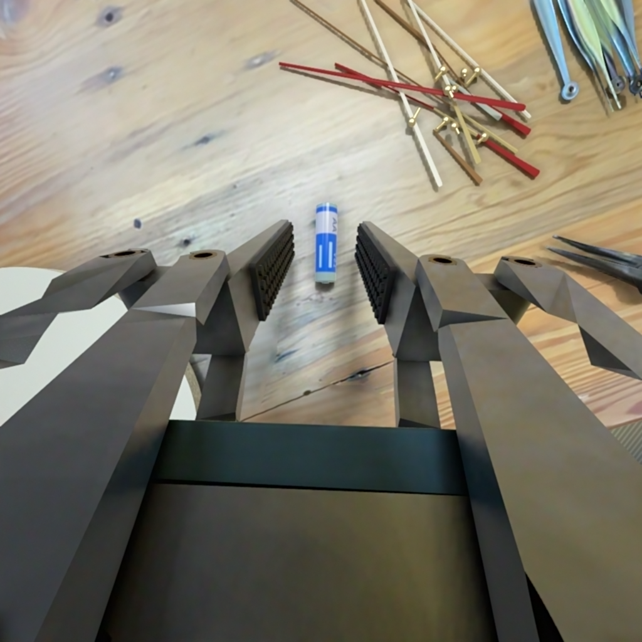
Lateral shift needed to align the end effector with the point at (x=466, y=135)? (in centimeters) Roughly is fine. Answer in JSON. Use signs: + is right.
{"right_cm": 9}

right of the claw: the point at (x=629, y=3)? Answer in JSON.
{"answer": true}

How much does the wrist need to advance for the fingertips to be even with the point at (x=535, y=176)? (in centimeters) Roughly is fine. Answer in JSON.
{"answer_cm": 4}

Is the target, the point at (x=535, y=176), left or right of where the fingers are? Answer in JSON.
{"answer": "right"}

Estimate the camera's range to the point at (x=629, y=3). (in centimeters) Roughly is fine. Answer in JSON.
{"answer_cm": 12}

